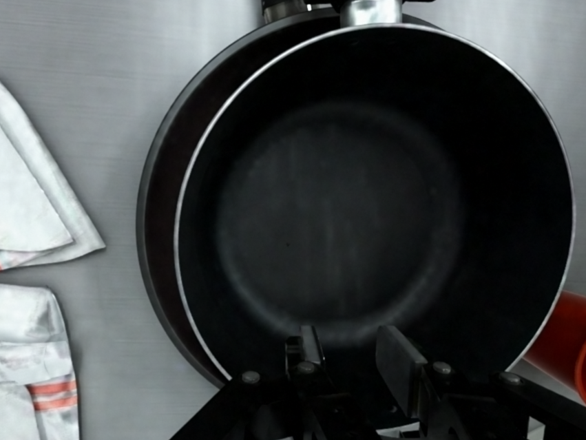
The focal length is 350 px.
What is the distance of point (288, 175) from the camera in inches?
11.72

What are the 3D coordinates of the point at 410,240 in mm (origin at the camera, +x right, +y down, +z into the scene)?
(104, 20, 323)

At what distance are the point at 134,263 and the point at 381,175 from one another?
228 mm

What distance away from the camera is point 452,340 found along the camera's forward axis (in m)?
0.28

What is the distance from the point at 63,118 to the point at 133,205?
0.282ft

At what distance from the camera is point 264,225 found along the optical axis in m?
0.30

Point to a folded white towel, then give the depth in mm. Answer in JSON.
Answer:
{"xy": [1, 372], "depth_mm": 251}

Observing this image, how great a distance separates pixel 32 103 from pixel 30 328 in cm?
17.7

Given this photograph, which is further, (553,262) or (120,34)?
(120,34)

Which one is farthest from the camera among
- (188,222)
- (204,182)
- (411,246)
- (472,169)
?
(411,246)

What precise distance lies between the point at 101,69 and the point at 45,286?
0.603 feet

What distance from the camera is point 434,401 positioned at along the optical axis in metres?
0.10

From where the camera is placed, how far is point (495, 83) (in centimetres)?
22.5

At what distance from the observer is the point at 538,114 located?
0.22m

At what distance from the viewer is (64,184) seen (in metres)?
0.27

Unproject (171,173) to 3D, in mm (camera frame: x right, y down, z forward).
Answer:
(-93, -34, 260)

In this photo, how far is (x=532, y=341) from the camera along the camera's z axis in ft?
0.76

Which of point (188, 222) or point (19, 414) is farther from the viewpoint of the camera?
point (19, 414)
